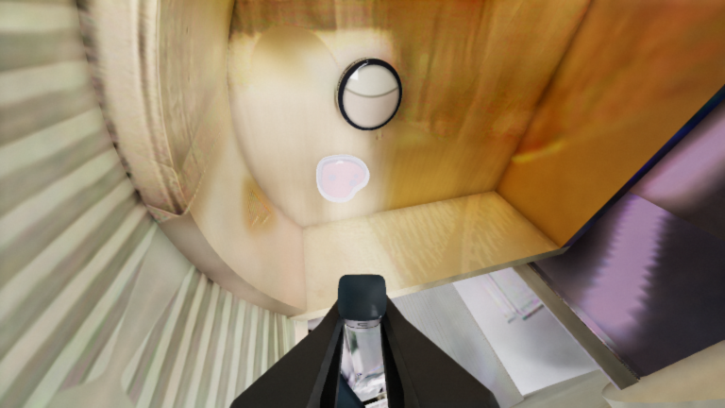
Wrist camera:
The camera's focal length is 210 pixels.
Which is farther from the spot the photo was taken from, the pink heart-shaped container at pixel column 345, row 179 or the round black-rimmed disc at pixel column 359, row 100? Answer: pink heart-shaped container
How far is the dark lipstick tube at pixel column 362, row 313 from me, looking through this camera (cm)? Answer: 8.9
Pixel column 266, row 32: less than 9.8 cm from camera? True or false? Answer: false
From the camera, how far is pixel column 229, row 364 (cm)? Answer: 12.2
